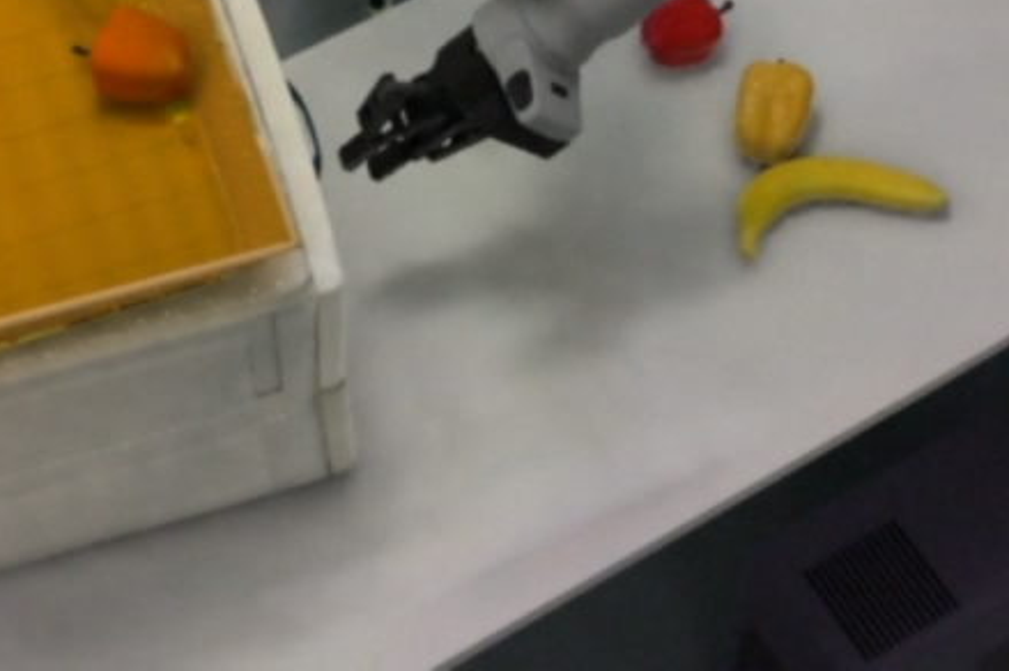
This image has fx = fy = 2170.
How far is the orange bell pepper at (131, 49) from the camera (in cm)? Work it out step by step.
Physical size ≈ 7.0 cm
Endpoints: (131, 7), (131, 100)
Size in the image = 100 − 7 = 93 px
Depth = focal length × physical size ÷ size in the image = 2170 × 7.0 ÷ 93 = 163.3 cm
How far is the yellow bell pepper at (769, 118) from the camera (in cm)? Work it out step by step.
Physical size ≈ 9.6 cm
Endpoints: (759, 162), (784, 62)
Size in the image = √((784 − 759)² + (162 − 62)²) = 103 px
Depth = focal length × physical size ÷ size in the image = 2170 × 9.6 ÷ 103 = 202.3 cm
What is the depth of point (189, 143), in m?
1.65
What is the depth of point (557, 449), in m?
1.89
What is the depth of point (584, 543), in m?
1.84
